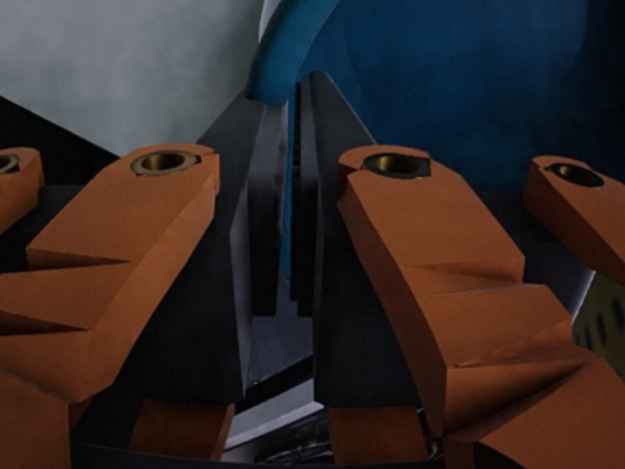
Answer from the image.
[INFO] the spot at (610, 109) distance from viewpoint: 9 inches
[INFO] the spot at (362, 71) distance from viewpoint: 8 inches
[INFO] the spot at (27, 11) distance from viewpoint: 5 inches
